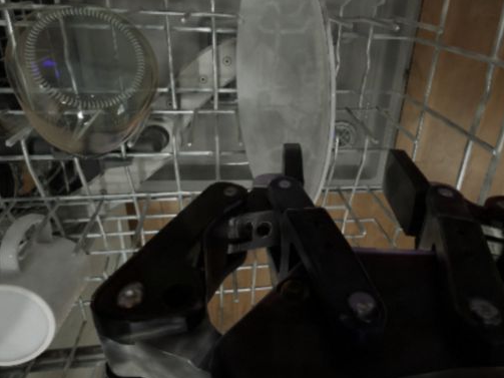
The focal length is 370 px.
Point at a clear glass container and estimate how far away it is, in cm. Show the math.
Pixel: (113, 66)
Opposite edges: (31, 123), (132, 22)
Size in the image = sqrt((132 - 31)**2 + (123 - 22)**2) = 143 px
Real size ~ 8.2 cm
Depth = focal length * real size / size in the image = 370 * 8.2 / 143 = 21.2 cm
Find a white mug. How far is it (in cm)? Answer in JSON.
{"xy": [9, 294], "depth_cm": 31.4}
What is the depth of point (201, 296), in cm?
8.1
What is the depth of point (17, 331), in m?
0.323
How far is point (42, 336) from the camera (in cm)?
32.8
